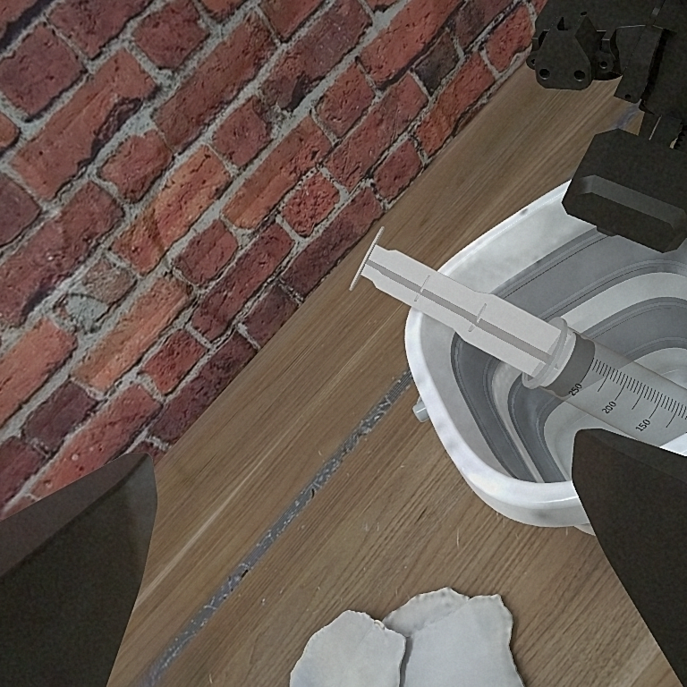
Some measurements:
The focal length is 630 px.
Operator: Tell me whether the jaws would still fall short of the clear syringe at pixel (660, 411) once pushed 0.6 metres along their axis.
Robot: no
Operator: Does the surface at (630, 51) lie closer than 0.7 metres to the tips of the claw?
Robot: yes
Operator: Sideways, where's the clear syringe at pixel (660, 411) compared to the fingertips? In meters, please.
Robot: 0.231 metres to the right
